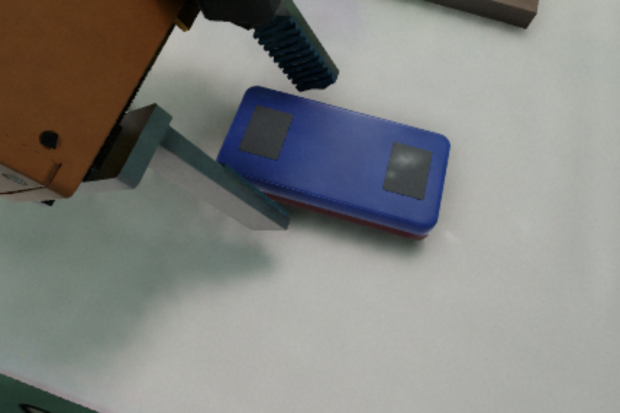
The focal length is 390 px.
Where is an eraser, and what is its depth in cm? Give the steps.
Position in the image: (304, 144)
Opposite edges: (227, 131), (443, 191)
Span in the image = sqrt((443 - 227)^2 + (191 - 131)^2) = 224 px
True span: about 11.1 cm
Depth = focal length * true span / span in the image = 390 * 11.1 / 224 = 19.3 cm
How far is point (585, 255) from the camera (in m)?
0.206
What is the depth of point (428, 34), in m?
0.259
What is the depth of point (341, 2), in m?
0.266
